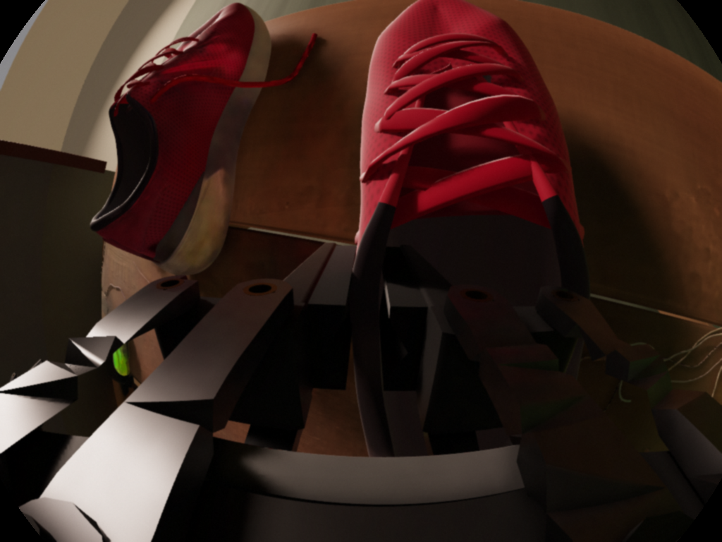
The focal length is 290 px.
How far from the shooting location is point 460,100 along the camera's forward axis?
8.3 cm

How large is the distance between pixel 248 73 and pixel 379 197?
0.780 feet

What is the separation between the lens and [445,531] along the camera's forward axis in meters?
0.014

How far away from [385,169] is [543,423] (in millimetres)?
59

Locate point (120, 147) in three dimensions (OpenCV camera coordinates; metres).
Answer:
(-0.209, -0.107, 0.171)

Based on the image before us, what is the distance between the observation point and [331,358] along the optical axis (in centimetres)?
6.0

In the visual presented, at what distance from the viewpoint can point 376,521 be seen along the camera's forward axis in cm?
1.5

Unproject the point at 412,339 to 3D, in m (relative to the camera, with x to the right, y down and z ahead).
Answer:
(0.011, 0.014, 0.057)

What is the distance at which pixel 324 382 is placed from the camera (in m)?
0.061

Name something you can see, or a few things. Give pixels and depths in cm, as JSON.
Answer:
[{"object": "red sneaker", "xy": [195, 126], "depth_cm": 18.1}]

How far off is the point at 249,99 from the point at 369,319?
23.9cm

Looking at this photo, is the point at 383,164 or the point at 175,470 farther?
the point at 383,164

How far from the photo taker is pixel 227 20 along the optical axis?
172mm

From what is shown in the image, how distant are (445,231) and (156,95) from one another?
0.215 m

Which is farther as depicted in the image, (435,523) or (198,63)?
(198,63)

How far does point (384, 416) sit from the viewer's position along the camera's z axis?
8.8cm

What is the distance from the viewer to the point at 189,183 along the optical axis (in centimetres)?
18.7

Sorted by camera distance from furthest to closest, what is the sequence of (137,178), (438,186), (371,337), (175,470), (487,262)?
(137,178) → (487,262) → (371,337) → (438,186) → (175,470)
